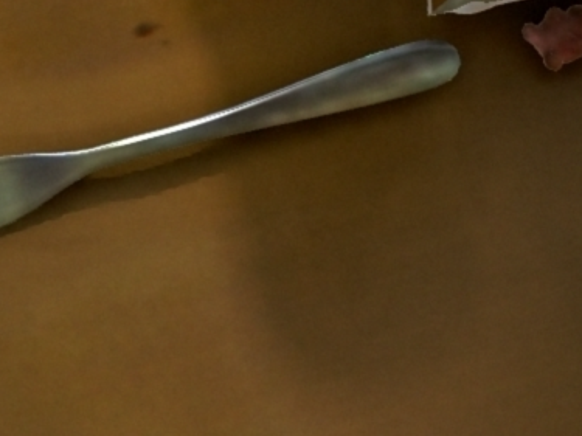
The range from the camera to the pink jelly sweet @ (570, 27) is 41.1cm.
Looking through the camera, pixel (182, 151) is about 40.3cm away.
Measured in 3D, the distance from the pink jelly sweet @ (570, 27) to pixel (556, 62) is 1.2cm.
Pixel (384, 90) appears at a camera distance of 40.7cm.
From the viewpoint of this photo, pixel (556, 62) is 40.8cm away.
